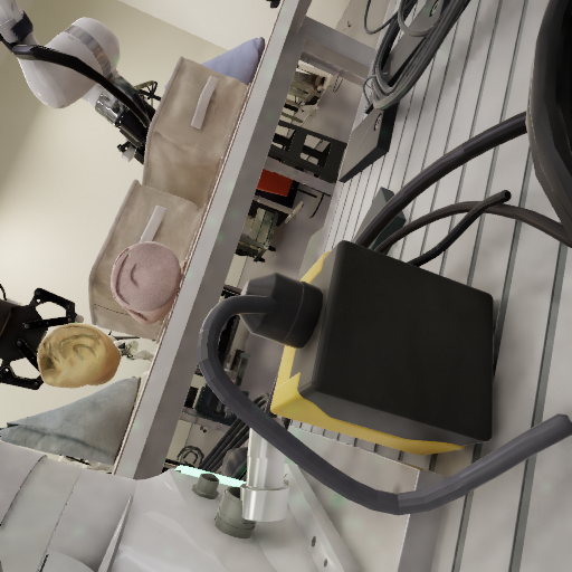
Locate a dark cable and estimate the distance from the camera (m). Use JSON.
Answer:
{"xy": [531, 217], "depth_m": 0.162}

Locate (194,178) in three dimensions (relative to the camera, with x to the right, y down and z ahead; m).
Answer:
(-0.180, -0.213, 0.961)

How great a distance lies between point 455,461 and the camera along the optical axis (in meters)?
0.21

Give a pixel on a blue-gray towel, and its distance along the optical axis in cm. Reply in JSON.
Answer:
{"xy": [62, 426], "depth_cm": 87.8}

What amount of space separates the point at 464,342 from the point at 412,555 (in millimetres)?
92

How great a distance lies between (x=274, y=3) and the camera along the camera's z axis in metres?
0.74

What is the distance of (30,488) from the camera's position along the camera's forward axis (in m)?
0.28

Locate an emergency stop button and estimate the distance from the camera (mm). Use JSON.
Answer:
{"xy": [336, 324], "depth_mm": 190}

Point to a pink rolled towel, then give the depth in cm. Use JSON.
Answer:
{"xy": [154, 291], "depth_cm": 54.6}

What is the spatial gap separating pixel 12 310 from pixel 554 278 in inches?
27.78

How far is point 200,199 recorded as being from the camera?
1036 millimetres

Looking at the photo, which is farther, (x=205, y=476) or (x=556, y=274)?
(x=205, y=476)

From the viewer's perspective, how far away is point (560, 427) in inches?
5.91

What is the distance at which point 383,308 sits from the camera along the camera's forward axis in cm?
20.1

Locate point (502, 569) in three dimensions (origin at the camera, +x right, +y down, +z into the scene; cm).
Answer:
(7.6, 9.9, 17.1)

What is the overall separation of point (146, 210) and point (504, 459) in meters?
0.81

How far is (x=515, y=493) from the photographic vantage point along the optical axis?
0.18m

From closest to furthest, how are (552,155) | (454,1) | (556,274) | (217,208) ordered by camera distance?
(552,155), (556,274), (454,1), (217,208)

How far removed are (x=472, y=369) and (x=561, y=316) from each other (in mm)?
40

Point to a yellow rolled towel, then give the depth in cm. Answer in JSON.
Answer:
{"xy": [66, 346], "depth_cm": 64.1}

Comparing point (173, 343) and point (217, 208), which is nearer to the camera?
point (173, 343)

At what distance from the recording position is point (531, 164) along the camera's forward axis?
23.8 cm
